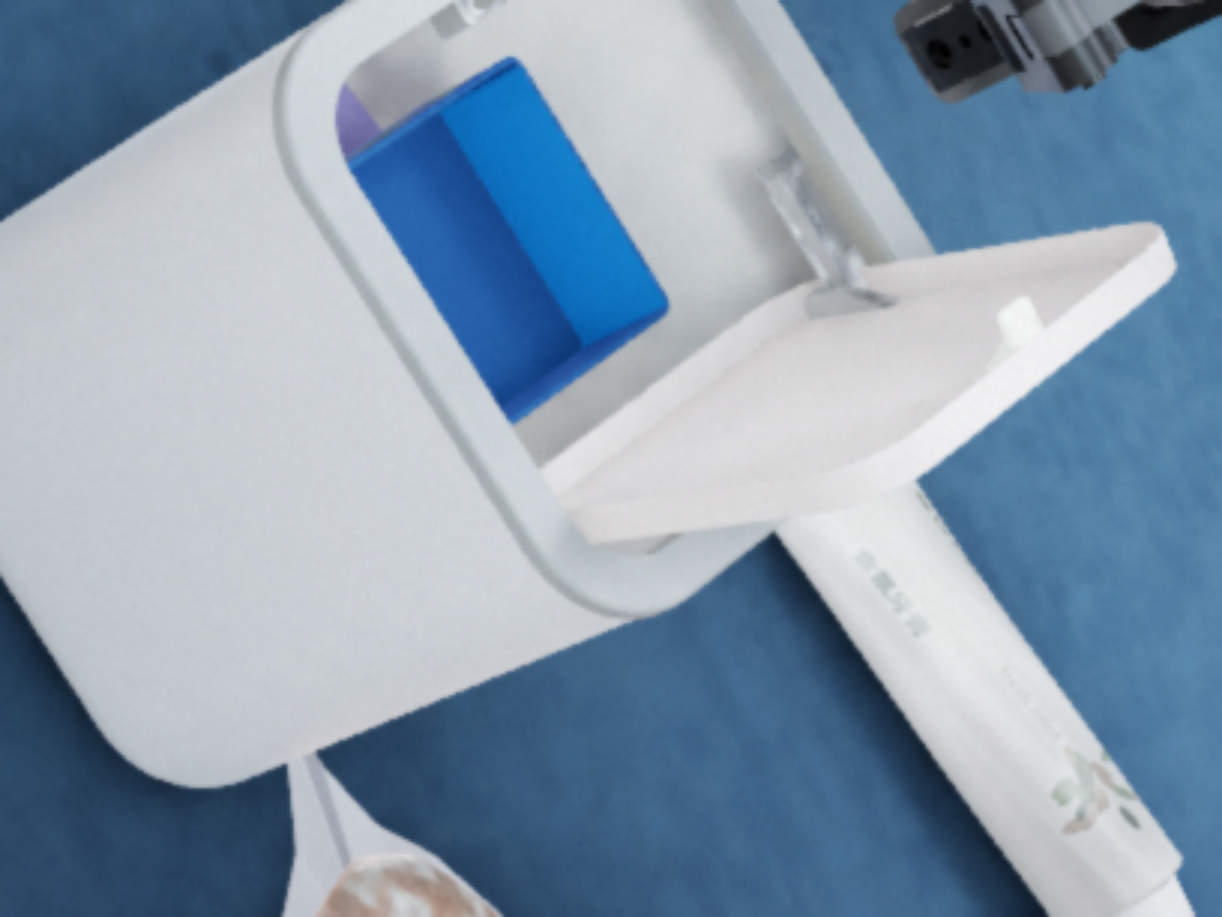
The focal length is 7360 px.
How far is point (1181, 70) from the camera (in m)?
1.90
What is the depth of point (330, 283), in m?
1.49
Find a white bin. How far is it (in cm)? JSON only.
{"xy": [396, 552], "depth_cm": 151.5}
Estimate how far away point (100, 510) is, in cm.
156.6
